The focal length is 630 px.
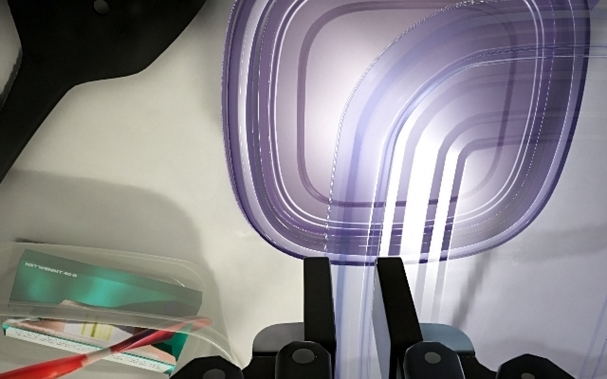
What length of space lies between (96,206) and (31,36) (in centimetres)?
8.7

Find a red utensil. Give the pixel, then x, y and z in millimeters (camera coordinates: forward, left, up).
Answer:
(38,370), at (288, 121, -83)

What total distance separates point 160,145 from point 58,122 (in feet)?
0.152

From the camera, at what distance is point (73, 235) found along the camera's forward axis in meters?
0.315

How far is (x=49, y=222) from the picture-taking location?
0.311 metres

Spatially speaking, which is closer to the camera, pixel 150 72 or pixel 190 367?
pixel 190 367

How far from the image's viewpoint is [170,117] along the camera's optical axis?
0.292m

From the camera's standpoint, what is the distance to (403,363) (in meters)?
0.135

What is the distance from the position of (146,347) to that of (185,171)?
97 millimetres

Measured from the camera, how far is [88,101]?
28.4 cm

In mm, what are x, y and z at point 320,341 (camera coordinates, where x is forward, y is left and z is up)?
(141, -4, -34)

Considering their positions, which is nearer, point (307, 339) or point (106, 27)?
point (307, 339)

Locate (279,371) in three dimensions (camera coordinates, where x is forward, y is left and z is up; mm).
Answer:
(129, 5, -37)

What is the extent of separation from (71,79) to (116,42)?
0.025 meters

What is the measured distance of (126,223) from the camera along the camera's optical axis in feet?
1.035

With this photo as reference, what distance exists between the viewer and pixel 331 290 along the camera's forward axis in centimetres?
15.8

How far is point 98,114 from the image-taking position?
0.288 metres

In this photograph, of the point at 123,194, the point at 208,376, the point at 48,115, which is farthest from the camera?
the point at 123,194
